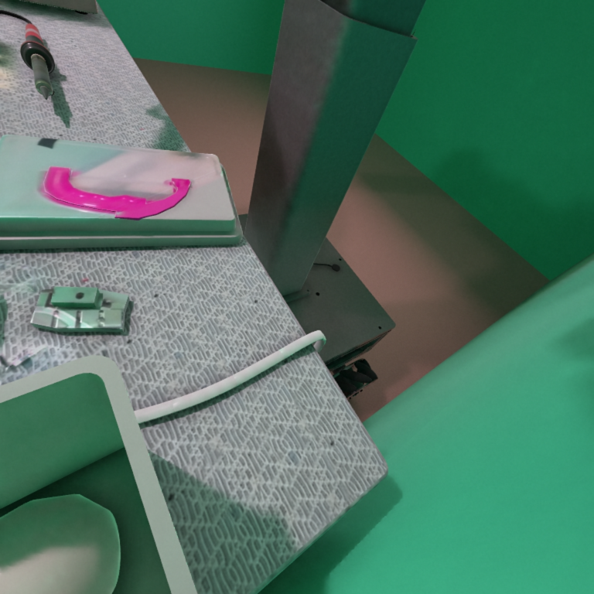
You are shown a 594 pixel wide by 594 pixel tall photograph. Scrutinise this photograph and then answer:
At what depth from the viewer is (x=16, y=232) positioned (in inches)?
7.14

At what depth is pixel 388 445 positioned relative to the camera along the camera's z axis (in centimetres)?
36.7

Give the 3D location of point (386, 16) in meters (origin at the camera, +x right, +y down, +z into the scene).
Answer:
(0.106, -0.334, 0.337)

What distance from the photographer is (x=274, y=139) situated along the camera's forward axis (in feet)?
1.568

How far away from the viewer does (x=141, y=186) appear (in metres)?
0.223

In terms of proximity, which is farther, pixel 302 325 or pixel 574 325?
pixel 302 325

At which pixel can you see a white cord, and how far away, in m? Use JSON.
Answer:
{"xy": [161, 407], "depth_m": 0.150}

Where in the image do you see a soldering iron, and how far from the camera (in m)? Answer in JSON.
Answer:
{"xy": [34, 54], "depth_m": 0.295}

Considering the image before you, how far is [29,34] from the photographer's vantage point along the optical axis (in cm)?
32.2

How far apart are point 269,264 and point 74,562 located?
1.838ft

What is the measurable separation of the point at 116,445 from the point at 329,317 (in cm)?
66.9

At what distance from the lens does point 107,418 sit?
0.105 meters

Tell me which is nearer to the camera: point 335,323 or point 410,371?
point 335,323

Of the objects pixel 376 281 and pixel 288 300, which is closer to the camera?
pixel 288 300

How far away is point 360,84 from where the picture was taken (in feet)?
1.248

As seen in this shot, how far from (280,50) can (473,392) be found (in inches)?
20.76

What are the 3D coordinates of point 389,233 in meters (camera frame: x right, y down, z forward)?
(0.548, -0.378, 1.675)

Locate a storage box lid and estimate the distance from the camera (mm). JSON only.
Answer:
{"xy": [75, 215], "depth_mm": 188}

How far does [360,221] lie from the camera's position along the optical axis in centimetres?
166.4

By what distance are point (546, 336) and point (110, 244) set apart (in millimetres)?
491
